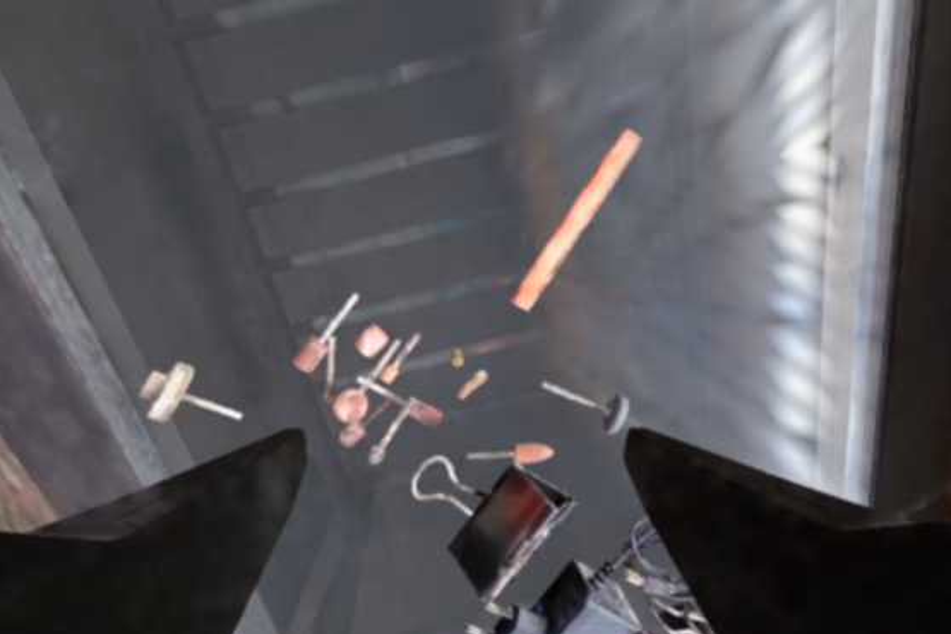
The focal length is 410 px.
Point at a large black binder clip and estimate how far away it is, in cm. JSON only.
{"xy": [499, 559], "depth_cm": 20.0}
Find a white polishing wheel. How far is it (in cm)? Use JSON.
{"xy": [165, 394], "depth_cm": 16.5}
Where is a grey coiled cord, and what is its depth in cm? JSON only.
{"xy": [636, 547], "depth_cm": 21.6}
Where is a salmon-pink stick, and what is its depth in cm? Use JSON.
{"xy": [545, 264], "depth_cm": 17.6}
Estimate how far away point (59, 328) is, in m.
0.18
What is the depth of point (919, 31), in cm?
16.5
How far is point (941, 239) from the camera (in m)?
0.19
